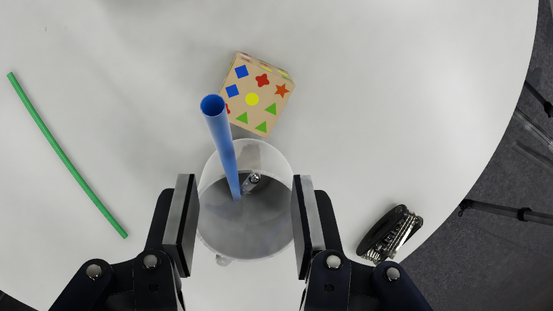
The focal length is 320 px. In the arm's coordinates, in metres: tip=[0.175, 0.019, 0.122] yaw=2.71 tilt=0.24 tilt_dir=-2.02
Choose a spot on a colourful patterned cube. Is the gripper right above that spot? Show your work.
Colourful patterned cube: pixel (247, 78)
Where the gripper would land: (244, 104)
Error right in the picture ≈ 0.003 m
Error up in the picture ≈ 0.022 m
Picture right, in the arm's axes = (cos(yaw), sin(yaw)) = (cos(2.71), sin(2.71)) = (-0.908, 0.418)
Picture up, in the arm's axes = (-sin(yaw), cos(yaw)) = (-0.418, -0.908)
Move = error right * picture right + error up * picture up = 0.003 * (-0.908, 0.418) + 0.022 * (-0.418, -0.908) = (-0.012, -0.019) m
Target = tip + move = (0.175, 0.019) + (-0.012, -0.019) = (0.163, 0.000) m
Distance to move = sqrt((-0.012)^2 + (-0.019)^2) = 0.022 m
Lined up (within 0.02 m)? 0.022 >= 0.02, so no
